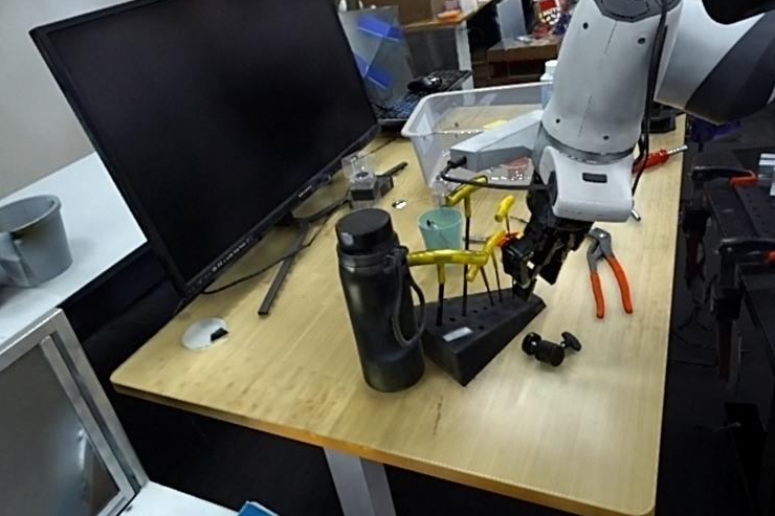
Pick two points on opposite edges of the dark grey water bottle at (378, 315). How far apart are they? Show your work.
Real size ≈ 9.4 cm
Edges: (350, 322), (425, 304)
Apparent size = √((425 − 350)² + (322 − 304)²) = 77 px
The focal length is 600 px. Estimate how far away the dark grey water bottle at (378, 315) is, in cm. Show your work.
Depth = focal length × real size / apparent size = 600 × 9.4 / 77 = 73.2 cm
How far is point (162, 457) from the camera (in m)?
1.831
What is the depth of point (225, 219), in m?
1.011
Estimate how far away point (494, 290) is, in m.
0.888
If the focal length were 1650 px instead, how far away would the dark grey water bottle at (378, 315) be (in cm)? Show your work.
Depth = focal length × real size / apparent size = 1650 × 9.4 / 77 = 201.4 cm
